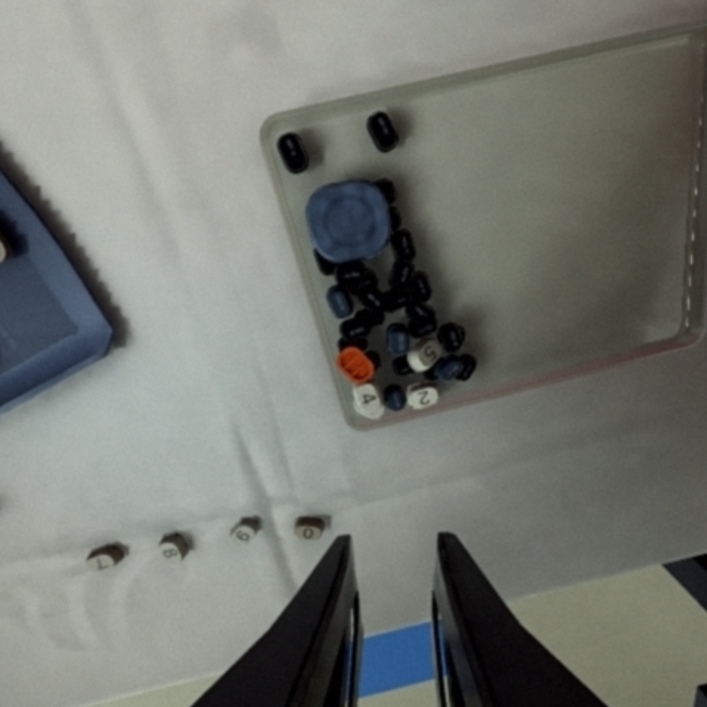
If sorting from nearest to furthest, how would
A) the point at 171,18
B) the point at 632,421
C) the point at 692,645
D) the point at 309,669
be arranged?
the point at 309,669
the point at 171,18
the point at 632,421
the point at 692,645

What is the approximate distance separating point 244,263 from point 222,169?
24 millimetres

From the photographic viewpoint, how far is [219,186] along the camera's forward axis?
0.12 meters

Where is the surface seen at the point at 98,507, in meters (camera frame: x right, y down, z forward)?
(-0.086, 0.056, 0.147)

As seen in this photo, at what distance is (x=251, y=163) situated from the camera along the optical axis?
0.12 metres

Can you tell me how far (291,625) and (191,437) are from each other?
0.310 feet

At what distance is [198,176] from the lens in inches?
4.77

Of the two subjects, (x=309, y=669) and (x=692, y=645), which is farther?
(x=692, y=645)

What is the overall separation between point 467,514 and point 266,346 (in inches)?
3.93

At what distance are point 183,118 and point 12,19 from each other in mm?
38

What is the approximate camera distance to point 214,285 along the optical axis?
128 millimetres

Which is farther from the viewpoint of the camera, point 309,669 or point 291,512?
point 291,512

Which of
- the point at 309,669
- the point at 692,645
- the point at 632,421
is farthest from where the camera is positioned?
the point at 692,645

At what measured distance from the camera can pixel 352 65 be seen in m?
0.11

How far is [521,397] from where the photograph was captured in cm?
13.5

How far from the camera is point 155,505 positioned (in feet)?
0.48

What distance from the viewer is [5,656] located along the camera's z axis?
0.16 m

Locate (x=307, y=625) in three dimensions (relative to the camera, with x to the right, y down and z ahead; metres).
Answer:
(-0.006, 0.042, 0.056)

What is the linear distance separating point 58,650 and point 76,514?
0.224 ft

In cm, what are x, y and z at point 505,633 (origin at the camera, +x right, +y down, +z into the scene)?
(2.2, 4.1, 5.0)

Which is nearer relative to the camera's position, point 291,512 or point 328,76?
point 328,76

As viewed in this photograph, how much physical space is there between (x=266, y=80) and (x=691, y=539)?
0.773 ft

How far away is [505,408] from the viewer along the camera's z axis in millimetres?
136
